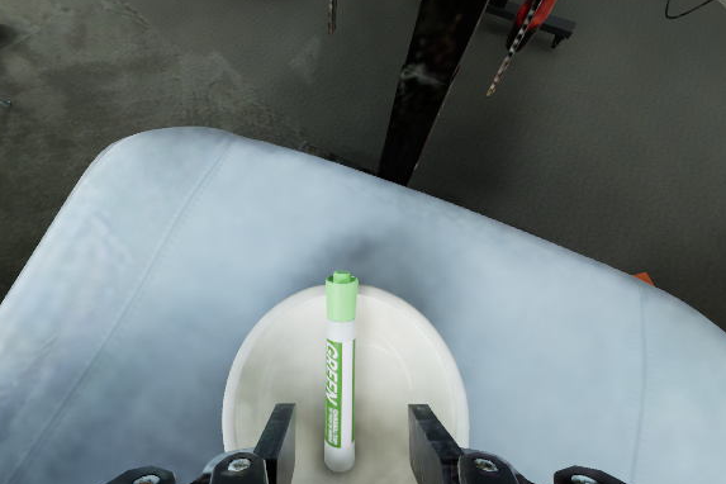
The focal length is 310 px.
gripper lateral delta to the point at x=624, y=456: Right: 17 cm
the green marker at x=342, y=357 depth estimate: 18 cm
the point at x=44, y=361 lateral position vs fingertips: Left: 20 cm
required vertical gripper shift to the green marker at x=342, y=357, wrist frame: Up: 1 cm
